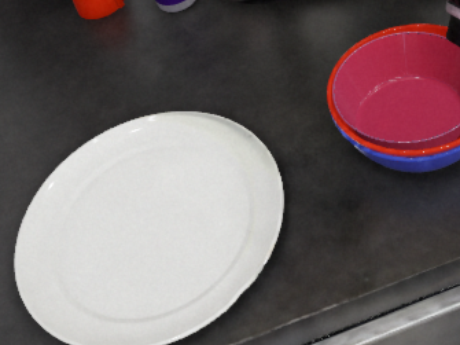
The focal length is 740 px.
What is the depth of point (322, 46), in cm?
71.8
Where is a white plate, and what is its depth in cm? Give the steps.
Pixel: (105, 217)
Edges: (20, 296), (277, 168)
Size in pixels = sqrt((277 - 20)^2 + (296 - 168)^2) = 287 px
Physical size ≈ 22.5 cm
Depth = focal length * physical size / size in pixels = 740 * 22.5 / 287 = 58.0 cm
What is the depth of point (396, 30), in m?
0.640
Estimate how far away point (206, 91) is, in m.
0.709
